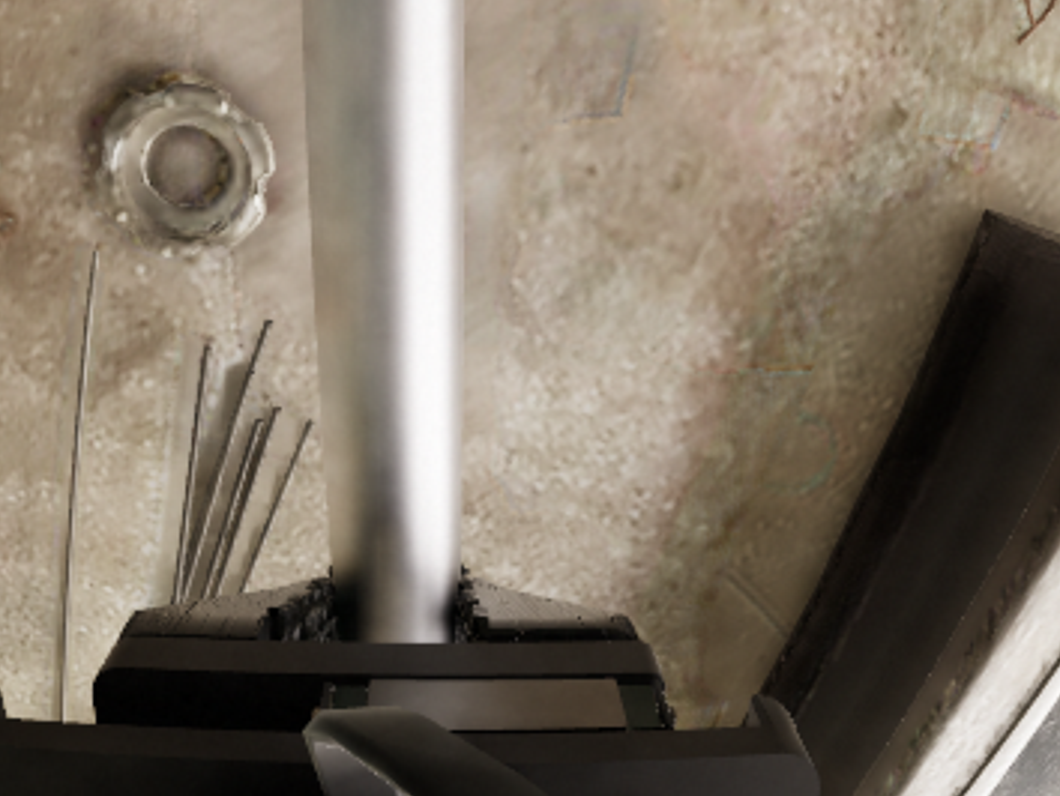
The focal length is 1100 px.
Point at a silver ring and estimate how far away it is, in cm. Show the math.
Location: (142, 124)
Edge pixels: (115, 110), (254, 228)
Apparent size = sqrt((254 - 115)^2 + (228 - 110)^2) = 182 px
Actual size ≈ 4.0 cm
Depth = focal length * actual size / apparent size = 1100 * 4.0 / 182 = 24.2 cm
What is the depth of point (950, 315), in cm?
25.2
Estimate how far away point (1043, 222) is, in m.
0.244
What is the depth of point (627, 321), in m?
0.256
